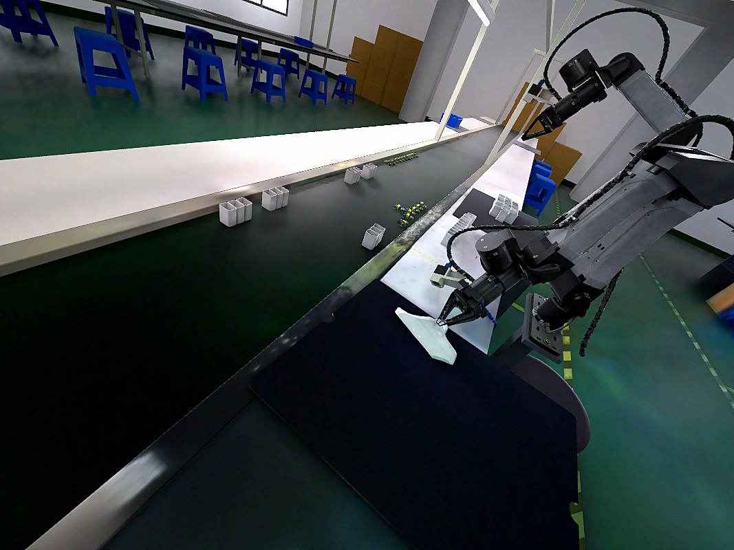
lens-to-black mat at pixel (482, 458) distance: 17.3 inches
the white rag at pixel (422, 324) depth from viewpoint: 23.8 inches
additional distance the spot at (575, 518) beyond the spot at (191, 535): 33.3 inches
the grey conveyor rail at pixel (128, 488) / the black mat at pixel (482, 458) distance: 18.4 inches
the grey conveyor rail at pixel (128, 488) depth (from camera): 12.0 inches
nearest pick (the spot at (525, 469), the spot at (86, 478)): The spot at (86, 478)
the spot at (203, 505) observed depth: 12.5 inches
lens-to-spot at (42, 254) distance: 19.0 inches
